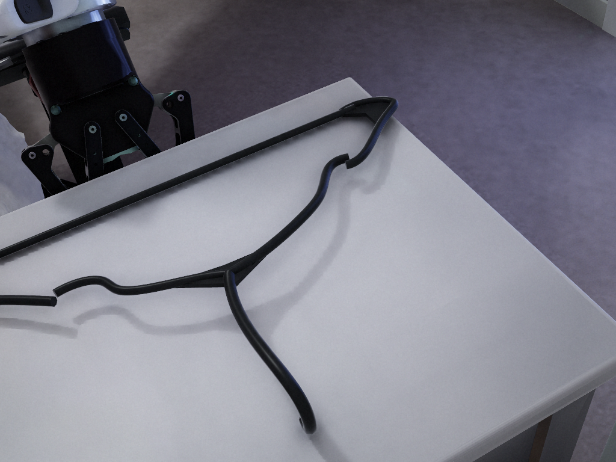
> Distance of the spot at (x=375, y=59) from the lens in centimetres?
184.4 cm.
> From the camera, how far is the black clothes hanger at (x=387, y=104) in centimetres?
56.6 cm.
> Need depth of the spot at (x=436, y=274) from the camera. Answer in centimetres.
45.5 cm.
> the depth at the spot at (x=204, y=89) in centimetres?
182.5 cm.
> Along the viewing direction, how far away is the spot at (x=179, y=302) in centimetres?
45.9 cm.
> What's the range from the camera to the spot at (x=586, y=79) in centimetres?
170.6 cm.
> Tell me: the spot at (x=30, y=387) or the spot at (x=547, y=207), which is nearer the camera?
The spot at (x=30, y=387).
